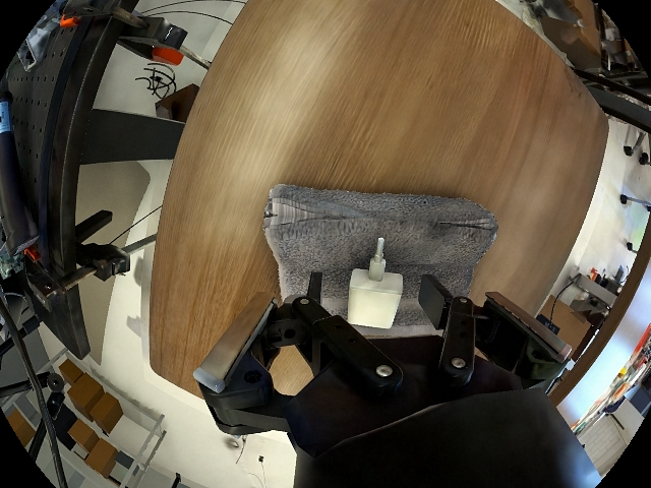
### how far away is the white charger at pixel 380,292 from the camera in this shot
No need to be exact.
0.17 metres

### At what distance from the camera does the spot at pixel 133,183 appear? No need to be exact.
0.91 metres

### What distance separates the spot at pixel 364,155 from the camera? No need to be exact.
0.19 metres

